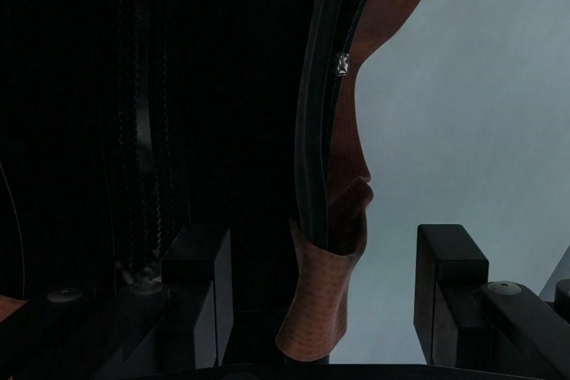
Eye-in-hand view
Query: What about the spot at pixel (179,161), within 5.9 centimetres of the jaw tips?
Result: yes
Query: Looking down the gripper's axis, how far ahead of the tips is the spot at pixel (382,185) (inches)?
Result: 9.7 inches
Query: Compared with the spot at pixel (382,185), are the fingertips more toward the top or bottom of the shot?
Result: bottom
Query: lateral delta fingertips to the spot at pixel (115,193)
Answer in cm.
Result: left: 4.1 centimetres
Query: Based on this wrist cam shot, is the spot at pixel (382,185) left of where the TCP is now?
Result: no
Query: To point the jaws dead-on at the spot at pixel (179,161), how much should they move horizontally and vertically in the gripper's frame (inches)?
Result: left: 1.1 inches / up: 0.6 inches
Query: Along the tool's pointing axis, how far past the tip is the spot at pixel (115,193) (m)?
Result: 0.021 metres
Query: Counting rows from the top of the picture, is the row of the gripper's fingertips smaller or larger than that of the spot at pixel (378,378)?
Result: smaller
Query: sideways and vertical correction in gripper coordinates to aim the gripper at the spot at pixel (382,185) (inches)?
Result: right: 1.3 inches / down: 1.9 inches
